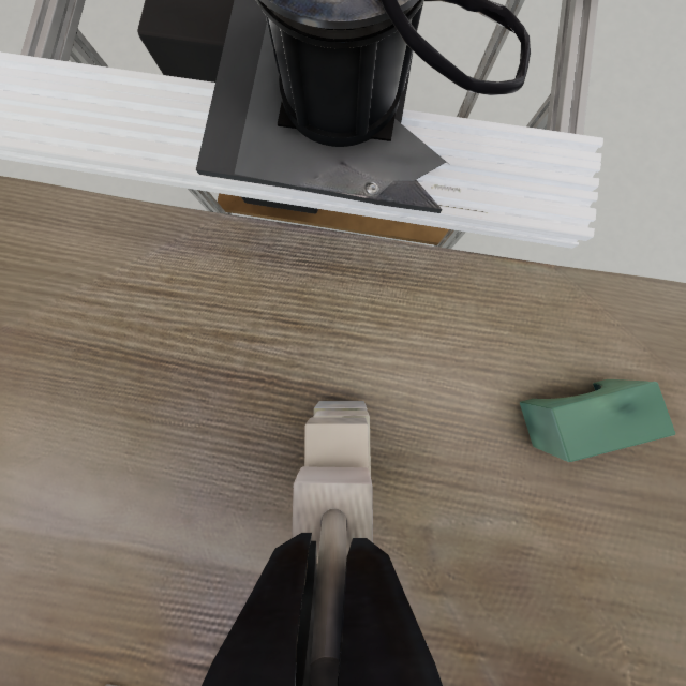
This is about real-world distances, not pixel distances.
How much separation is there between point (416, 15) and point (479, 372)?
0.694ft

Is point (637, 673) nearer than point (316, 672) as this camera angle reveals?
No

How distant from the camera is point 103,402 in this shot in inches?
7.29

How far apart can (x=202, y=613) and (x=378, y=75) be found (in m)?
0.350

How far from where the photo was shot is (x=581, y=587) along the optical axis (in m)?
0.170

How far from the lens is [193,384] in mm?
185

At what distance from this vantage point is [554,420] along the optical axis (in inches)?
5.91

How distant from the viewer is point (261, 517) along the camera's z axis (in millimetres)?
177

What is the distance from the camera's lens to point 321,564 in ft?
0.270

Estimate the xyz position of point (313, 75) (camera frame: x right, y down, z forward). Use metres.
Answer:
(-0.017, -0.155, 0.157)

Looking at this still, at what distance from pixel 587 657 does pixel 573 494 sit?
9.6 centimetres

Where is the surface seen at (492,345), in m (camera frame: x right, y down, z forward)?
(0.101, 0.002, 0.183)

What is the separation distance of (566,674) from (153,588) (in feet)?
0.863

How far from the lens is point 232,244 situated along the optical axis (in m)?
0.192

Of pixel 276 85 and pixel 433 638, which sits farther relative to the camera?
pixel 276 85

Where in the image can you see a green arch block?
[640, 422]

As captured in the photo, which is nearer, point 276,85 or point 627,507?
point 627,507

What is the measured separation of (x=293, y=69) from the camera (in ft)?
0.511
